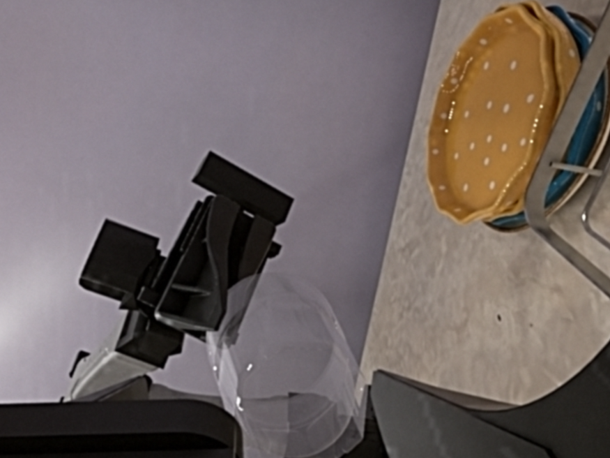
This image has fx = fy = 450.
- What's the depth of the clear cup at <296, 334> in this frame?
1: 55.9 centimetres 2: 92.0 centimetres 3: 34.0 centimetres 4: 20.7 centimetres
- 4
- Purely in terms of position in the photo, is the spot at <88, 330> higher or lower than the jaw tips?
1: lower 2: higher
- 2
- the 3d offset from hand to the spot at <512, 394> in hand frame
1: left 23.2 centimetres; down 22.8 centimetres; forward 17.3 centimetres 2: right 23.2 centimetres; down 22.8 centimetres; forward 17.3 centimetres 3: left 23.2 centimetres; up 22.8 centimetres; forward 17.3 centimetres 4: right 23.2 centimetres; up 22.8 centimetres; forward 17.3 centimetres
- 2
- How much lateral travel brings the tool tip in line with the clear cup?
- Right 1.8 centimetres
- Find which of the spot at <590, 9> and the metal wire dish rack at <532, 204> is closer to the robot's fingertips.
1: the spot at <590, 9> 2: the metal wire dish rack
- 2
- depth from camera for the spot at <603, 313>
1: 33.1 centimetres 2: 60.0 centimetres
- 1
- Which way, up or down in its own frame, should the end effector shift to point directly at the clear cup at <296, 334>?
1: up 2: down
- 2
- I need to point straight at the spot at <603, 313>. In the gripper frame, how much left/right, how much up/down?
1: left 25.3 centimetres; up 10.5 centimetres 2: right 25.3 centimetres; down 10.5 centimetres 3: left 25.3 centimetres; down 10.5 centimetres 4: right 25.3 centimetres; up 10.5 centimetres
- 2
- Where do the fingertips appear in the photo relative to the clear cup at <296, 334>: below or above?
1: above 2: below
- 2
